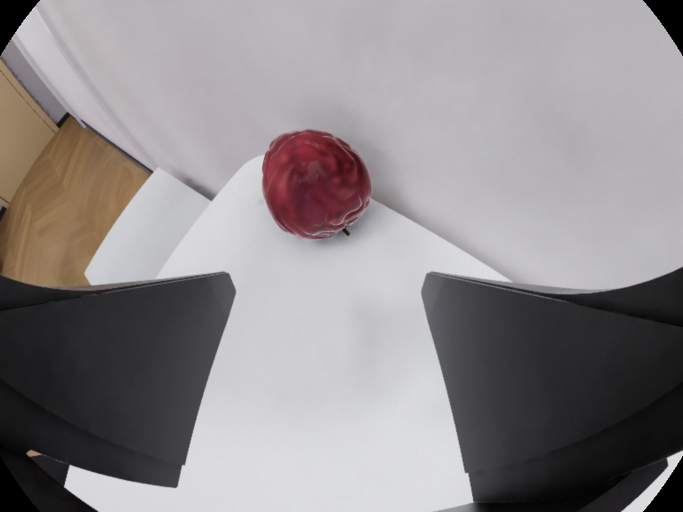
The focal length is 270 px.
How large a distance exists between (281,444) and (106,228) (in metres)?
1.50

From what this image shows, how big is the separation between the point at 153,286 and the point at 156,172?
0.71 meters

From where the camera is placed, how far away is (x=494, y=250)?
0.632ft

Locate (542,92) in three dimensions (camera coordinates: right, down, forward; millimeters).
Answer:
(84, -68, 78)

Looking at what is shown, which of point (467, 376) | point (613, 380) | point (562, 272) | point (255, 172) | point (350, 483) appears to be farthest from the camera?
point (255, 172)

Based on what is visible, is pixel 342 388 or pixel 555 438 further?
pixel 342 388

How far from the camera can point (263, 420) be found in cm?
15.1

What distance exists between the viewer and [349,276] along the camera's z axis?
0.18 m

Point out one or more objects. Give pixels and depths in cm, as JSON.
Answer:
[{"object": "red apple", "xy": [313, 183], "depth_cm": 13.9}]

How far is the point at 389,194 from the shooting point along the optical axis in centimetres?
21.5

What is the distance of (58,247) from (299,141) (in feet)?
6.24

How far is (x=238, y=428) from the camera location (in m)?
0.15

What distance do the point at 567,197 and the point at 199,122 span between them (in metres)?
0.38

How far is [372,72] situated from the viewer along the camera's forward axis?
0.12 meters

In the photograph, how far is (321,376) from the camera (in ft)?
0.53

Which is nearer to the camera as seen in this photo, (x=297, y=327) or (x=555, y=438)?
(x=555, y=438)

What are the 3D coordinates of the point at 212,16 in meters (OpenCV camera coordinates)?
(-0.089, -0.167, 0.122)

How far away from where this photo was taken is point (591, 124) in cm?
7.1
